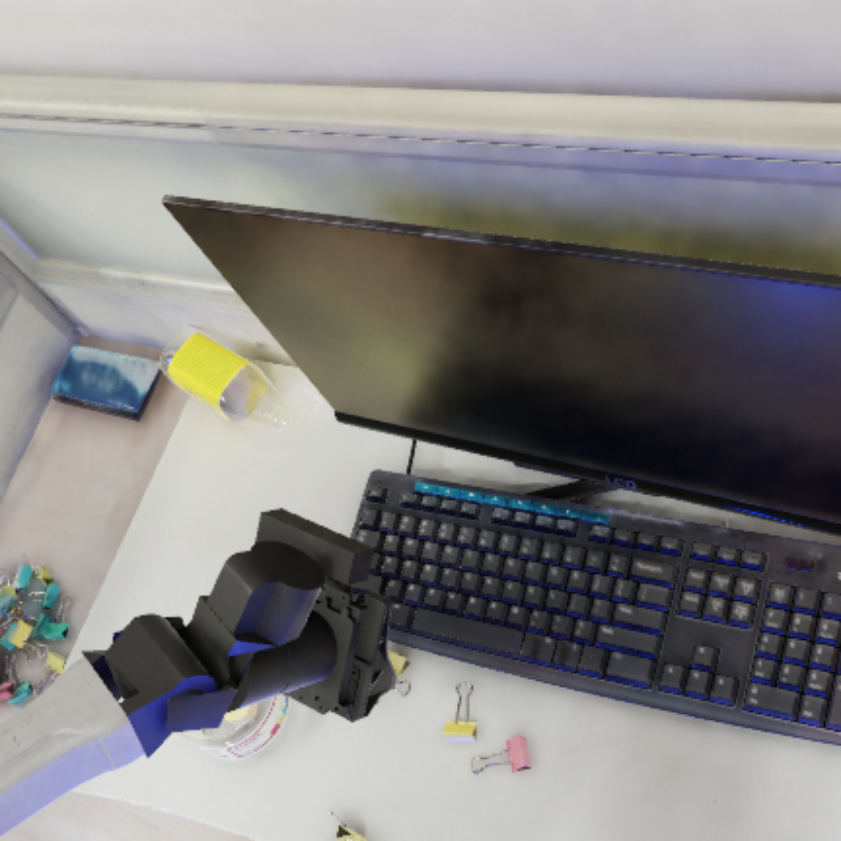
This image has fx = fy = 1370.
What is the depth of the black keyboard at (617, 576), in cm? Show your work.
Physical span ~ 15.0 cm
Edge pixels: (595, 694), (630, 512)
Apparent span = sqrt((630 - 595)**2 + (694 - 512)**2) = 185 px
Distance = focal length * physical span / apparent span = 1370 * 15.0 / 185 = 111.1 cm
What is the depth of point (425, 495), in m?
1.21
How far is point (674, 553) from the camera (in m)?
1.08
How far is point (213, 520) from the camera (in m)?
1.34
